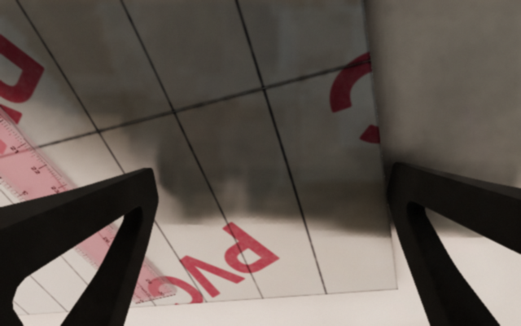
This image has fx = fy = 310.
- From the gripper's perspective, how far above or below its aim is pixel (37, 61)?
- up: 39 mm
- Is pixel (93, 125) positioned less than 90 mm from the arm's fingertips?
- yes
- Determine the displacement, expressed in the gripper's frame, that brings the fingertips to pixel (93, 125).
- left: 61 mm, up: 18 mm, forward: 8 mm
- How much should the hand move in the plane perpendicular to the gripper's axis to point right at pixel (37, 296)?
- left: 130 mm, down: 92 mm
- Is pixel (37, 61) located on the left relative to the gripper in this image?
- yes
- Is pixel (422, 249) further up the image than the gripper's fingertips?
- no
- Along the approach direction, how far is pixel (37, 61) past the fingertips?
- ~8 mm
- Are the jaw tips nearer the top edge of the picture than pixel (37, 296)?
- yes
